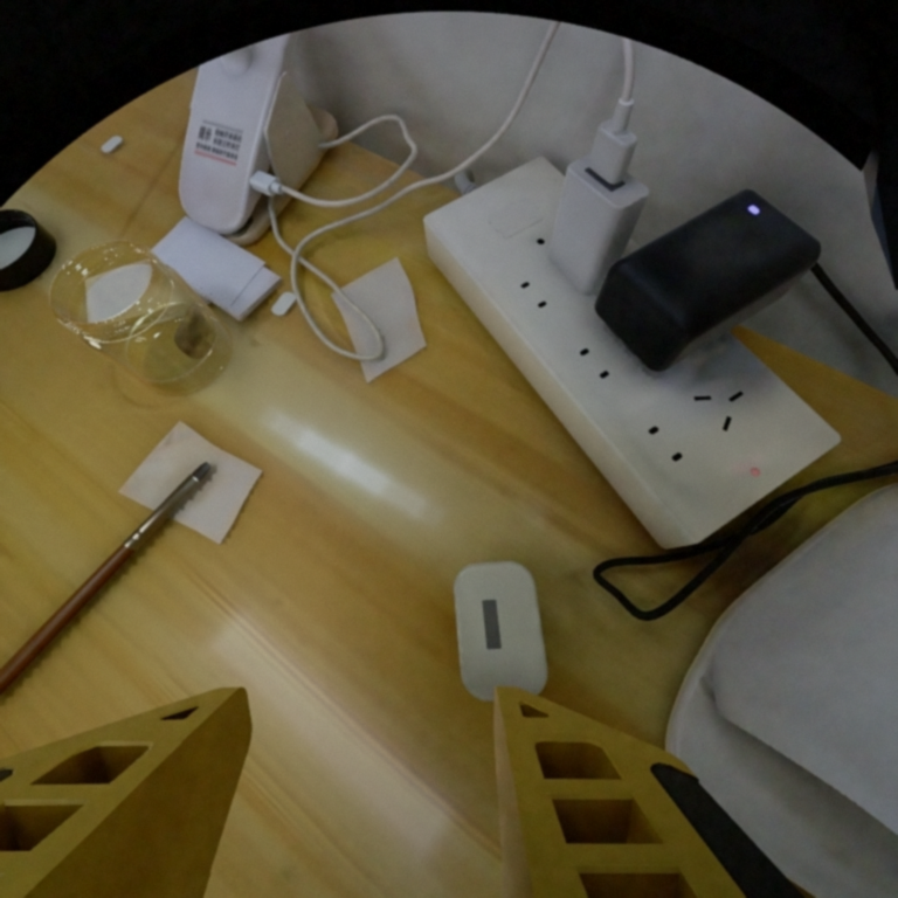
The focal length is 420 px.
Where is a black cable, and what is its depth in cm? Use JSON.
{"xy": [840, 479], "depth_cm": 16.1}
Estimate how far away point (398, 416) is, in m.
0.202
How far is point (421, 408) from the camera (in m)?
0.203
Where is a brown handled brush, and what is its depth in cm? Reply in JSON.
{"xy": [77, 598], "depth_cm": 17.3}
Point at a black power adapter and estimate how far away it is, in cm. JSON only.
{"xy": [669, 312], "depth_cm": 14.0}
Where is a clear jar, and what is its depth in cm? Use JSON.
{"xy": [140, 332], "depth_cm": 17.3}
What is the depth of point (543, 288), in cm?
18.7
